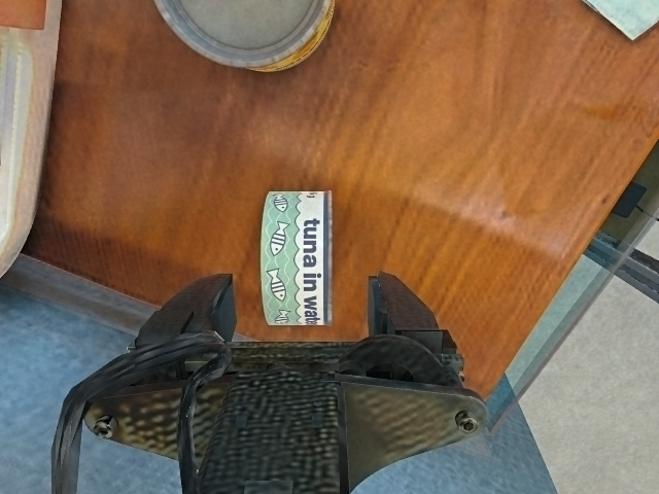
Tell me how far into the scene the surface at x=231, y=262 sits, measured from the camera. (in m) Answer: Depth: 0.242 m.
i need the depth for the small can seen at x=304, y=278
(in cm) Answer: I'd say 17.4 cm.
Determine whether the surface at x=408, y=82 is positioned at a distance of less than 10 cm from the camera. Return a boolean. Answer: false
